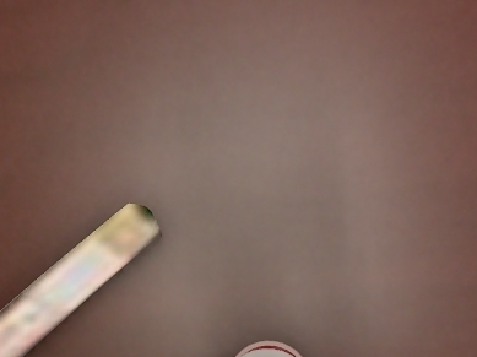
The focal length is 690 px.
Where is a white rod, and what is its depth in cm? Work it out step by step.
Pixel: (133, 236)
Endpoints: (43, 274), (74, 310)
Size in the image = sqrt((74 - 43)**2 + (310 - 274)**2) = 48 px
True size ~ 1.2 cm
Distance from the camera = focal length * true size / size in the image = 690 * 1.2 / 48 = 17.2 cm
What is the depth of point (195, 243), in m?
0.19
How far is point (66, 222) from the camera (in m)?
0.19
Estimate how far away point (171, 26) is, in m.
0.19
